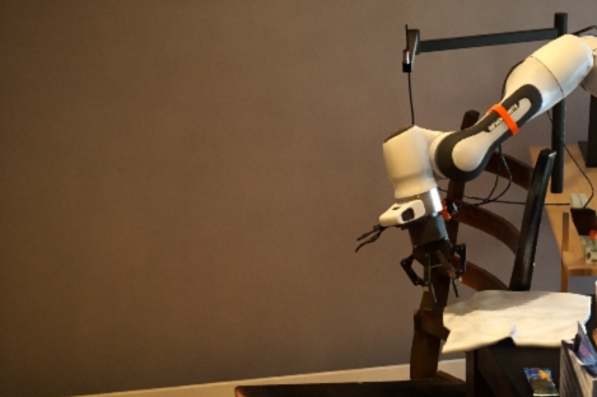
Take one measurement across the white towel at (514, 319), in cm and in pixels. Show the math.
True size ≈ 30.2 cm
Edge pixels: (443, 323), (590, 315)
Size in the image = sqrt((590 - 443)^2 + (323 - 315)^2) = 147 px
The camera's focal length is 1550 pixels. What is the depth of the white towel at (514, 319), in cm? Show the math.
Distance from the camera = focal length * true size / size in the image = 1550 * 30.2 / 147 = 318.4 cm
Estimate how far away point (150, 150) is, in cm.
418.2
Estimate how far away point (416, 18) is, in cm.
424.6
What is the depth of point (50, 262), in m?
4.22
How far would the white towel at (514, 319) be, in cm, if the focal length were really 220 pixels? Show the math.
Distance from the camera = focal length * true size / size in the image = 220 * 30.2 / 147 = 45.2 cm
